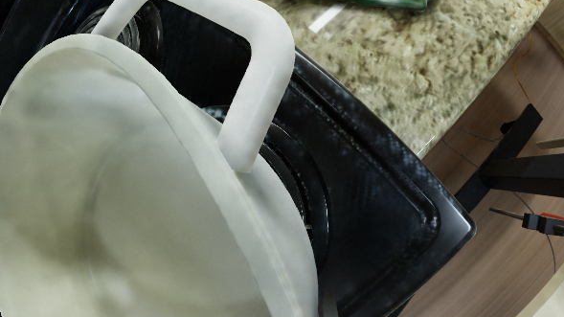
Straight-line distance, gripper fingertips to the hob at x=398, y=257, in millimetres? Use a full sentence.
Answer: Right now, the hob at x=398, y=257 is 95 millimetres from the gripper tips.
